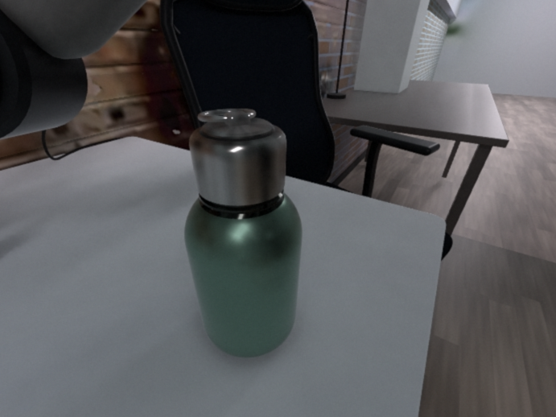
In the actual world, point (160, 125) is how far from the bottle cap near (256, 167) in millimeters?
About 641 mm.
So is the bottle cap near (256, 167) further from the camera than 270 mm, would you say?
No.
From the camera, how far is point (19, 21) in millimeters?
Somewhere near 105 mm.
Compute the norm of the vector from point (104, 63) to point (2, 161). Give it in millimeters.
It's about 248 mm.
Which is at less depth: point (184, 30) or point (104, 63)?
Point (104, 63) is the nearer one.
